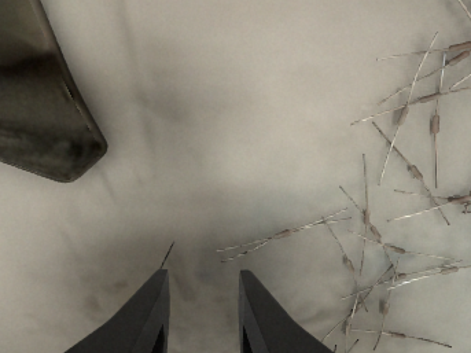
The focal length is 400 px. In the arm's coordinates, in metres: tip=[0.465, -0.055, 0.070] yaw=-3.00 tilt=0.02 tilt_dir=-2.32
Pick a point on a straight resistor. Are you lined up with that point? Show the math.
Straight resistor: at (431, 98)
Where the gripper would land: (203, 196)
Error right in the image: about 0.081 m
Error up in the image: about 0.041 m
Image right, in the arm's axes = (cos(yaw), sin(yaw)) = (cos(-3.00), sin(-3.00)) = (-0.990, -0.141)
Image up, in the arm's axes = (-sin(yaw), cos(yaw)) = (0.141, -0.990)
Move = error right * image right + error up * image up = 0.081 * (-0.990, -0.141) + 0.041 * (0.141, -0.990) = (-0.074, -0.052) m
Target = tip + move = (0.465, -0.055) + (-0.074, -0.052) = (0.391, -0.107) m
Length of the move = sqrt((-0.074)^2 + (-0.052)^2) = 0.090 m
Lined up (within 0.02 m)? 0.090 >= 0.02, so no
